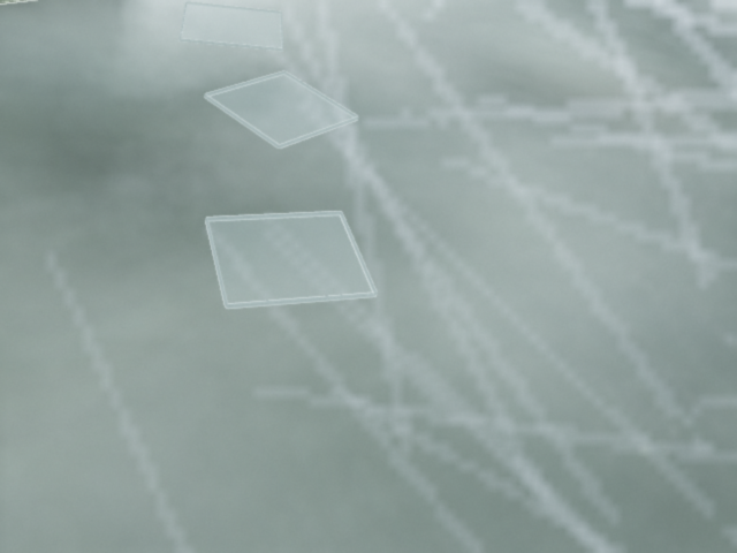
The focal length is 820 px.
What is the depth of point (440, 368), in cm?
25.5
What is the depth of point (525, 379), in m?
0.26
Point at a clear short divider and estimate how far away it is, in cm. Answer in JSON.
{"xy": [279, 263], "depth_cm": 28.0}
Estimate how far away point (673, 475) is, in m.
0.23
